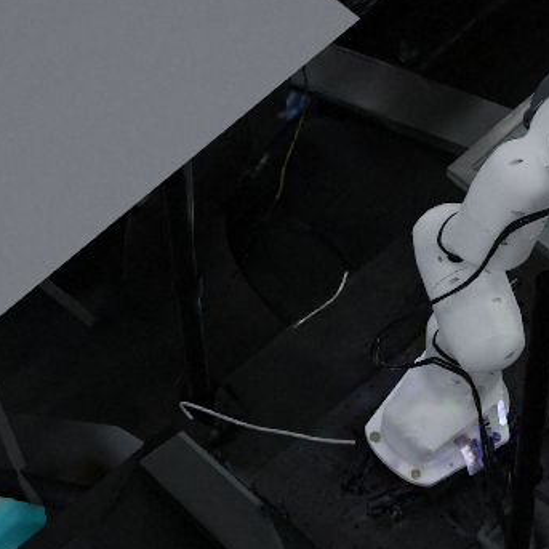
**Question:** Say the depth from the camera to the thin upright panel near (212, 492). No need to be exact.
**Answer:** 3.6 m.

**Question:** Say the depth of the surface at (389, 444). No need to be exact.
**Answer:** 3.9 m.

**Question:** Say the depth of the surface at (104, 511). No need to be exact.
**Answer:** 3.9 m.

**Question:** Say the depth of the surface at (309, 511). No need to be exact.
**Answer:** 3.9 m.

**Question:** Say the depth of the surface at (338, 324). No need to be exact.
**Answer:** 4.1 m.

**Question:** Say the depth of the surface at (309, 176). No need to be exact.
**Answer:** 4.9 m.

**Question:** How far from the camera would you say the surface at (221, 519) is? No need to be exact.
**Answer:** 3.7 m.

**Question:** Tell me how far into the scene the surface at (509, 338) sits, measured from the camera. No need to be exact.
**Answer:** 3.6 m.

